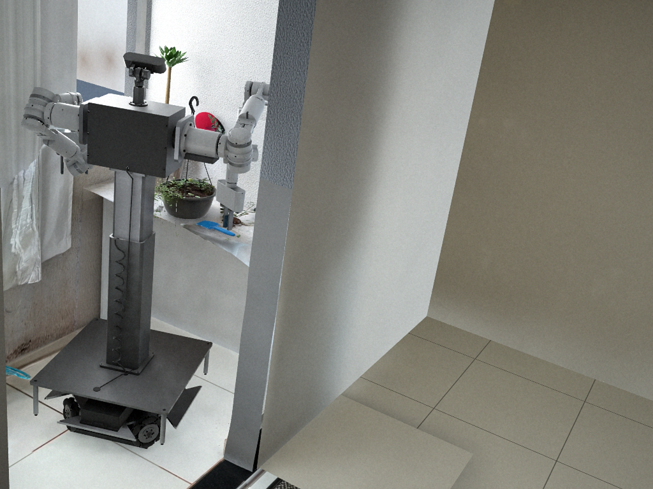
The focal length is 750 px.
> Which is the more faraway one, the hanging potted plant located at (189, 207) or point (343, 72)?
The hanging potted plant located at (189, 207).
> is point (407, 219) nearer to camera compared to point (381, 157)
No.
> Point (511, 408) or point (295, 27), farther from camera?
Point (511, 408).
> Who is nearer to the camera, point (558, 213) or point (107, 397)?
Point (107, 397).
